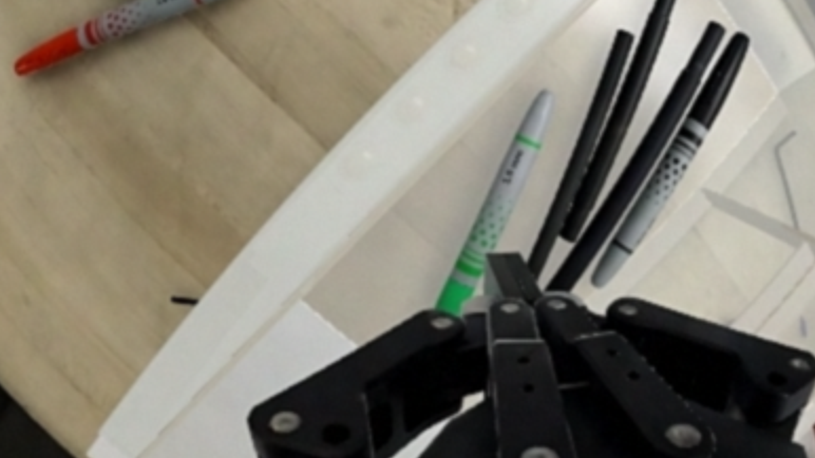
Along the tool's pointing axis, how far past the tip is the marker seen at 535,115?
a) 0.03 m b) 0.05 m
a) 0.03 m
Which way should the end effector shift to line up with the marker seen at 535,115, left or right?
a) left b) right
b) right
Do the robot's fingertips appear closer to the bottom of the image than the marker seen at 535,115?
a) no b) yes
b) yes
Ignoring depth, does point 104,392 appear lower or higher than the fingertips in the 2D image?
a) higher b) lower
b) lower
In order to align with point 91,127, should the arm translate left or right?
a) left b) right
a) left
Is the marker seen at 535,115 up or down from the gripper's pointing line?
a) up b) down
a) up
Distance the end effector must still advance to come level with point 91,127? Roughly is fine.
0.04 m
